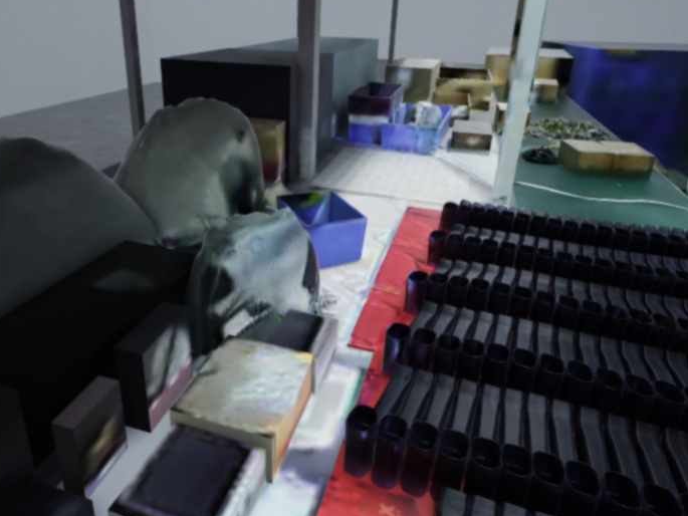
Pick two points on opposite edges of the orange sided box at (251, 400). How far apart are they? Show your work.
Actual size ≈ 11.3 cm
Edges: (195, 376), (300, 422)
Apparent size = √((300 − 195)² + (422 − 376)²) = 115 px
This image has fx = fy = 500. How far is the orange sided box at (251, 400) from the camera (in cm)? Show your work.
Depth = focal length × actual size ÷ apparent size = 500 × 11.3 ÷ 115 = 49.1 cm
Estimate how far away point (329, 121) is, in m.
1.50
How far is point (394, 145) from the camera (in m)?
1.49
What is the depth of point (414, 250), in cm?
87.7
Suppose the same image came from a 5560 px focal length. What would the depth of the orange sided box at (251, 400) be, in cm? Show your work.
Depth = focal length × actual size ÷ apparent size = 5560 × 11.3 ÷ 115 = 546.3 cm
